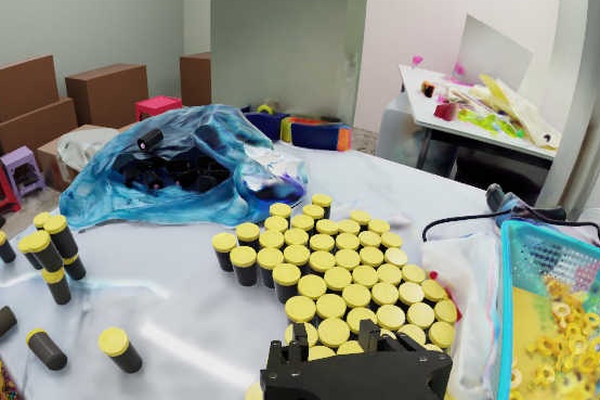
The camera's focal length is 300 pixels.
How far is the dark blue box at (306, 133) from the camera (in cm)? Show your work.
Real span ≈ 17.7 cm
Opposite edges: (280, 130), (350, 138)
Span in the image = √((350 − 280)² + (138 − 130)²) = 70 px
Distance = focal length × real span / span in the image = 300 × 17.7 / 70 = 75.9 cm
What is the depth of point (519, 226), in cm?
34.3
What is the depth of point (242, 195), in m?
0.48
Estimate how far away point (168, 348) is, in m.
0.29
